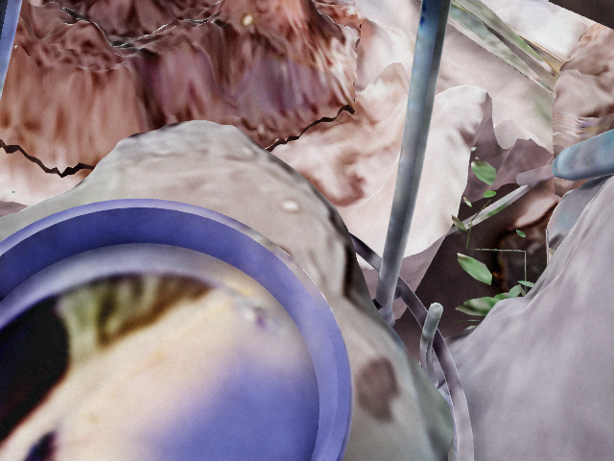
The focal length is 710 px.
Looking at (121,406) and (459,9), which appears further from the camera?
(459,9)

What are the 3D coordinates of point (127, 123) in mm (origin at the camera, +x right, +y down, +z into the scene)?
(-116, -69, 456)

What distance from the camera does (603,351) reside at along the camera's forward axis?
27.0 centimetres

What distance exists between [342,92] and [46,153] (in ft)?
0.74

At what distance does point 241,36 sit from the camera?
0.52 m

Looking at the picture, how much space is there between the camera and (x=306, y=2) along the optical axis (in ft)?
1.81

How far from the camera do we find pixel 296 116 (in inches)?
20.93

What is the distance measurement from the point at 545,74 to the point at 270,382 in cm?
52.4

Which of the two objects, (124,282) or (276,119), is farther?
(276,119)

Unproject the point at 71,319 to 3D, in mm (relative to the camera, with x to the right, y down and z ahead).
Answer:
(-58, 22, 175)

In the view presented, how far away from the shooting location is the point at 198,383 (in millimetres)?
172

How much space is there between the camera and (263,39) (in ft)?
1.71

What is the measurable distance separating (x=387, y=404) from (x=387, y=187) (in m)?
0.23

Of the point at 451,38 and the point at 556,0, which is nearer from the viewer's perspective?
the point at 556,0

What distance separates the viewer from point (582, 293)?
280 mm

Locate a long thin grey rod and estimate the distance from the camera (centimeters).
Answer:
(428, 20), 20.6 centimeters

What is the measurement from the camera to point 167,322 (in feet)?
0.59

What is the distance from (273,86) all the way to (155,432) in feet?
1.29
